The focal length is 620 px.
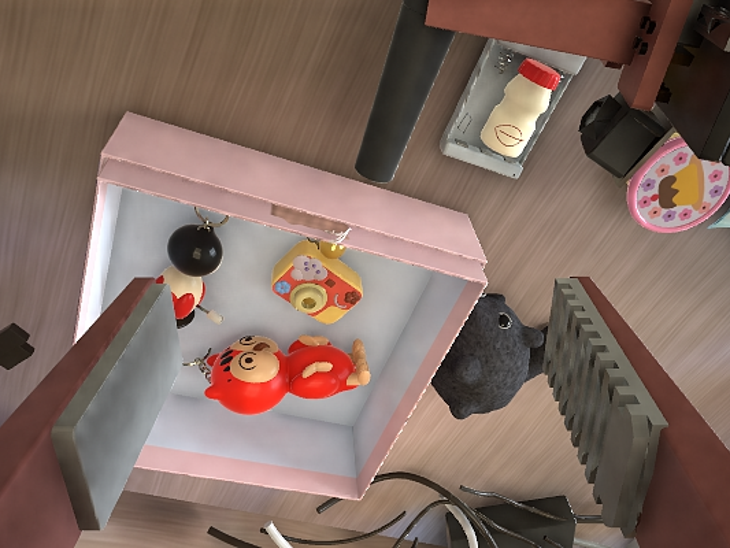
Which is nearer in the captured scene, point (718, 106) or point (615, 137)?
point (718, 106)

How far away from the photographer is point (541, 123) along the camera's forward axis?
336mm

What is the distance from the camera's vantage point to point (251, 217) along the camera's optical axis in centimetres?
28.9

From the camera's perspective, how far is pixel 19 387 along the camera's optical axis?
427mm

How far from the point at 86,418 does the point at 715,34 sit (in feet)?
0.573

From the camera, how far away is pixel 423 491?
1.750 ft

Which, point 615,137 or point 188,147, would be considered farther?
point 188,147

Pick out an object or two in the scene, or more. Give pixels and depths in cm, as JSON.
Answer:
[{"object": "cable", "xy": [412, 477], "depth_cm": 50.9}, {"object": "red figure keychain", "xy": [245, 371], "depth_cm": 37.6}, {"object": "black cylinder", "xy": [412, 56], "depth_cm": 22.5}, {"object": "small figure keychain", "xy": [184, 250], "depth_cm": 33.9}, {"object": "pink box", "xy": [134, 144], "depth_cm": 29.8}]

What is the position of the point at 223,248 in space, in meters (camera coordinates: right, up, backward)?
(-0.083, 0.015, -0.371)

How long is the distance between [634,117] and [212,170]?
19.0 centimetres

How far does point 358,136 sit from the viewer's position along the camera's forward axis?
0.341 metres

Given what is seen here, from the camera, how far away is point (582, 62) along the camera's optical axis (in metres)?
0.312

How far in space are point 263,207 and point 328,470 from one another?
0.698ft

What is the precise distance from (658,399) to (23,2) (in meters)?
0.319

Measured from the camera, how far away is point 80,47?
0.304m

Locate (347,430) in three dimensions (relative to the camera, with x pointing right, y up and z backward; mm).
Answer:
(-13, -117, -465)

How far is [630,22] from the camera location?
0.199 metres

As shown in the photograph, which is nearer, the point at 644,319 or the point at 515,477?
the point at 644,319
